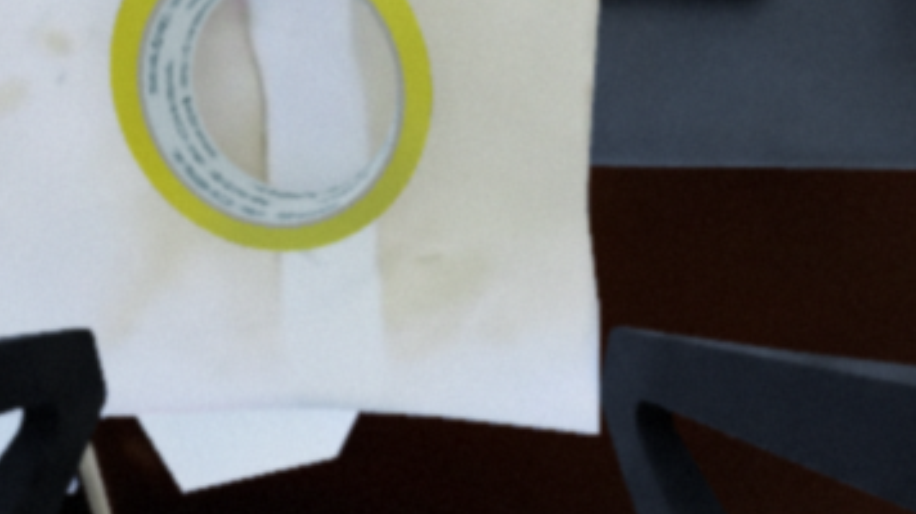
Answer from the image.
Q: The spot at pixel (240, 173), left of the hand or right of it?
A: left
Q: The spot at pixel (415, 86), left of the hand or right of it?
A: right
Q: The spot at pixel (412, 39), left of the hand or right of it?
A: right
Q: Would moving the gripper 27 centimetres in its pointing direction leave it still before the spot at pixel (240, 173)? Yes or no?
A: no
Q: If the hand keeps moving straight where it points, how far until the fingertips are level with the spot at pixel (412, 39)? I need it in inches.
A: approx. 4 inches
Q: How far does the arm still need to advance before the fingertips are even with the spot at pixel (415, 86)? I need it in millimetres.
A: approx. 93 millimetres
